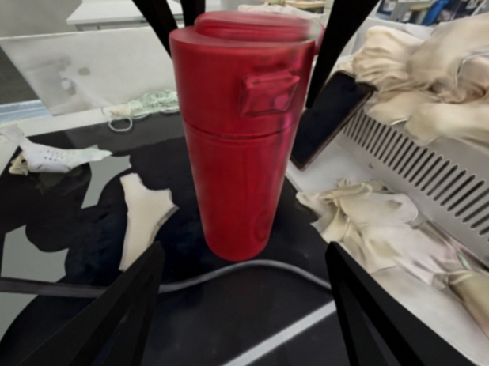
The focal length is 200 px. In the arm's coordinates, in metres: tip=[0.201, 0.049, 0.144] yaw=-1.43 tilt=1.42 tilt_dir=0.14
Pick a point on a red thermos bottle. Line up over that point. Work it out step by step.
Red thermos bottle: pixel (233, 149)
Where the gripper would land: (244, 302)
Offset right in the image ~ -0.007 m
Offset up in the image ~ 0.024 m
Image right, in the arm's axes = (cos(yaw), sin(yaw)) = (cos(-1.43), sin(-1.43)) = (0.140, -0.990)
Image up, in the arm's axes = (-sin(yaw), cos(yaw)) = (0.990, 0.140)
Move = offset right * image right + offset up * image up = -0.007 * (0.140, -0.990) + 0.024 * (0.990, 0.140) = (0.023, 0.010) m
New position = tip + move = (0.201, 0.049) + (0.023, 0.010) = (0.224, 0.059) m
Distance to move = sqrt(0.023**2 + 0.010**2) = 0.025 m
Lined up to begin with (within 0.02 m)? 0.025 >= 0.02, so no
